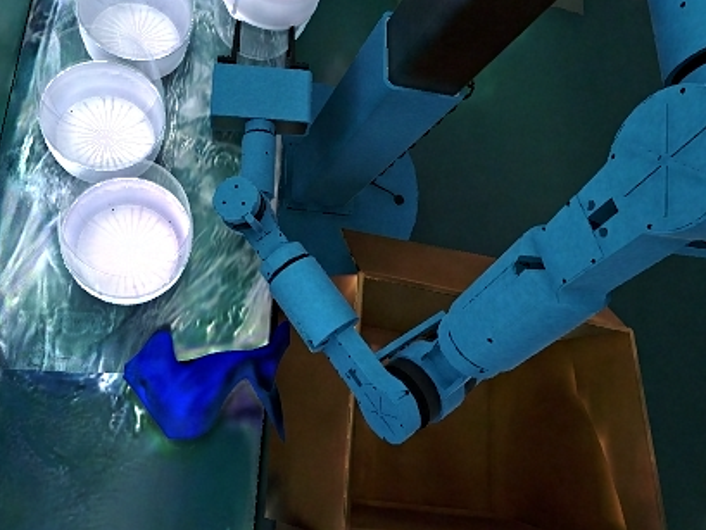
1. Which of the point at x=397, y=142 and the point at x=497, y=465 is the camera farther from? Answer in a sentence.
For the point at x=397, y=142 versus the point at x=497, y=465, the deeper object is the point at x=497, y=465.
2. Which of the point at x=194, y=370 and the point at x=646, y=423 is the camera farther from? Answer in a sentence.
For the point at x=194, y=370 versus the point at x=646, y=423, the deeper object is the point at x=646, y=423.
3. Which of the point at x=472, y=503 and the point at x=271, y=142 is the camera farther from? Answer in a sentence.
For the point at x=472, y=503 versus the point at x=271, y=142, the deeper object is the point at x=472, y=503.
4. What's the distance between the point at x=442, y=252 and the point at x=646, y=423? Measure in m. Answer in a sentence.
The distance of the point at x=442, y=252 from the point at x=646, y=423 is about 0.54 meters.
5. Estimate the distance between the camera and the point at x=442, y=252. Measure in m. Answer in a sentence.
The point at x=442, y=252 sits 1.31 meters from the camera.
